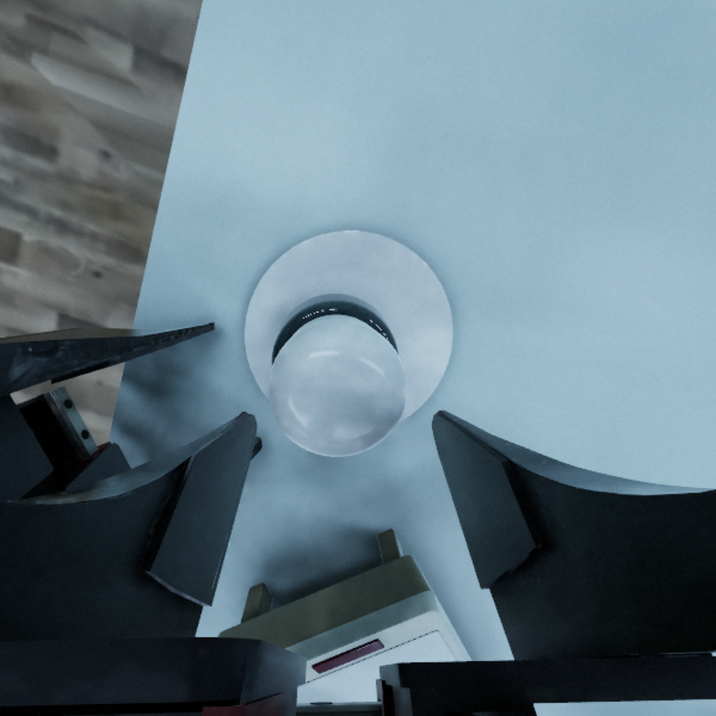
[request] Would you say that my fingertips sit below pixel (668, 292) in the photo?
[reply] Yep.
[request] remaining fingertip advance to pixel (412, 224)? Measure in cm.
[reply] Roughly 10.5 cm ahead of the tips.
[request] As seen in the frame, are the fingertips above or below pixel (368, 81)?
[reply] The fingertips appear below pixel (368, 81) in the frame.
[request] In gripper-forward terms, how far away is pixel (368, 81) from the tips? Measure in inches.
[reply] Still 5.7 in.
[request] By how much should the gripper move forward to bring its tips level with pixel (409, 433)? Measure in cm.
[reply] Estimated 3.2 cm.
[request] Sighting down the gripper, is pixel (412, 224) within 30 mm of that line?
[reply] nope
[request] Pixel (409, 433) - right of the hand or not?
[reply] yep
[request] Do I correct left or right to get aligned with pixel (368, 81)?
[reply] That's right.
